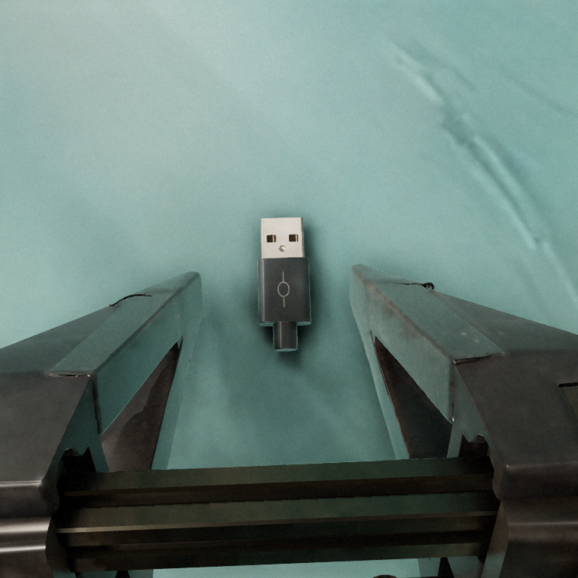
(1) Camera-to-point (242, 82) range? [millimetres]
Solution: 192
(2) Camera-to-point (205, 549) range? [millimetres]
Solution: 86
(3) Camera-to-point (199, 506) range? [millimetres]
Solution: 84
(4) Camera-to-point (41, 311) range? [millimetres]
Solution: 175
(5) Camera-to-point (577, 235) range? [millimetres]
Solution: 181
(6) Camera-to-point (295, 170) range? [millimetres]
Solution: 185
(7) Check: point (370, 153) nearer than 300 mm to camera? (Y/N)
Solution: Y
